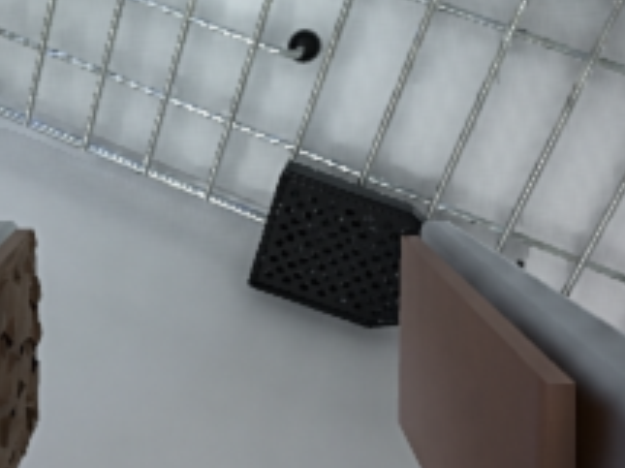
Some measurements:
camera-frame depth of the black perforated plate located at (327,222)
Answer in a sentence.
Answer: The black perforated plate located at (327,222) sits about 12.9 inches away.
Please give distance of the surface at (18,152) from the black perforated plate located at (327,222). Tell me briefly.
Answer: Estimated: 5.6 inches.
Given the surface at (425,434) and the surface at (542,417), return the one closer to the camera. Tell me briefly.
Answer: Closer: the surface at (542,417)
